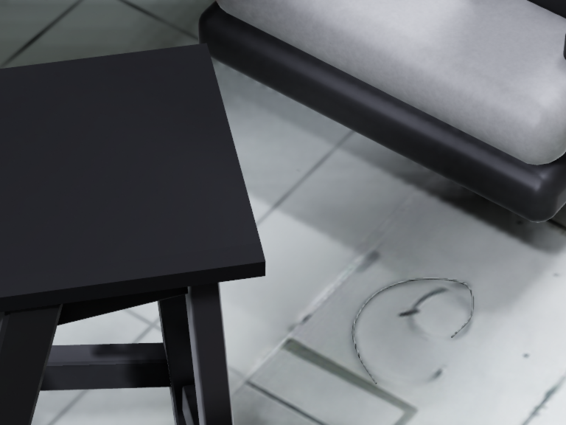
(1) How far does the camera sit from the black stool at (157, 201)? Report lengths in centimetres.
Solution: ~237 centimetres
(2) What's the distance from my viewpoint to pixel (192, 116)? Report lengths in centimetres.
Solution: ~244 centimetres
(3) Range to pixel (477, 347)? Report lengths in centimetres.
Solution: ~300 centimetres
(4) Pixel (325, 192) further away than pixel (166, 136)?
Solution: yes
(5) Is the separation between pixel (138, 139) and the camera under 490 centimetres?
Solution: yes
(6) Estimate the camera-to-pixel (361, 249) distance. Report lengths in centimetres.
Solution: ~310 centimetres
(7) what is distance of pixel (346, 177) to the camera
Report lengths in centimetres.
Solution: ~318 centimetres
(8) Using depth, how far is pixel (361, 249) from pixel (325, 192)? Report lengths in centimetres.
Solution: ~10 centimetres
